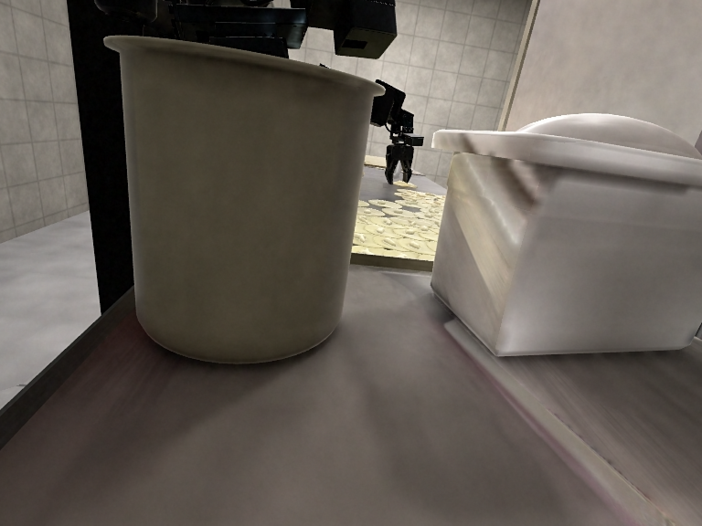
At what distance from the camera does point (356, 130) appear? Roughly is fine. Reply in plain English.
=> Somewhere near 26 cm.
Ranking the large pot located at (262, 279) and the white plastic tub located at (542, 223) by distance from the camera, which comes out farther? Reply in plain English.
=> That's the white plastic tub.
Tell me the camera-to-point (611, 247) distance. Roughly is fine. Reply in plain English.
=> Roughly 32 cm from the viewpoint.
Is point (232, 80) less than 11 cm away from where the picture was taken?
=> No.
